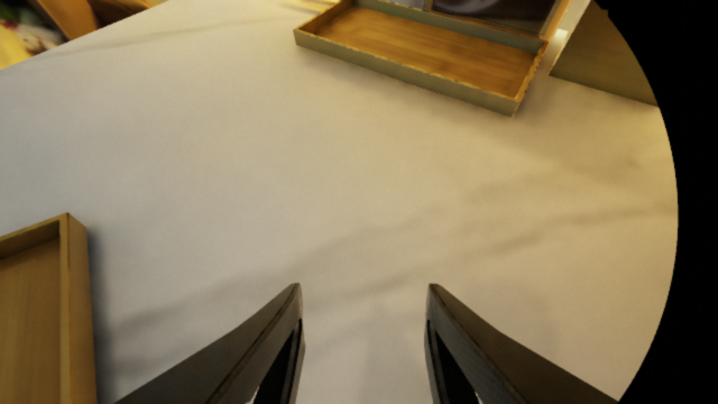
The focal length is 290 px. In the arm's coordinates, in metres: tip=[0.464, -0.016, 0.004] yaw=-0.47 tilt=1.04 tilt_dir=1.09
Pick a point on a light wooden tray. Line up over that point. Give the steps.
Light wooden tray: at (413, 49)
Spot straight below the gripper: (360, 345)
Offset right in the image ≈ 0.069 m
Offset up in the image ≈ 0.333 m
Image right, in the arm's axes = (cos(yaw), sin(yaw)) = (cos(-0.47), sin(-0.47)) = (0.892, -0.453)
Image up, in the arm's axes = (-sin(yaw), cos(yaw)) = (0.453, 0.892)
Move = offset right × image right + offset up × image up = 0.069 × (0.892, -0.453) + 0.333 × (0.453, 0.892) = (0.212, 0.266) m
Target = tip + move = (0.464, -0.016) + (0.212, 0.266) = (0.676, 0.250) m
Distance to move = √(0.212² + 0.266²) = 0.340 m
Lined up before the move (within 0.02 m)? 0.340 ≥ 0.02, so no
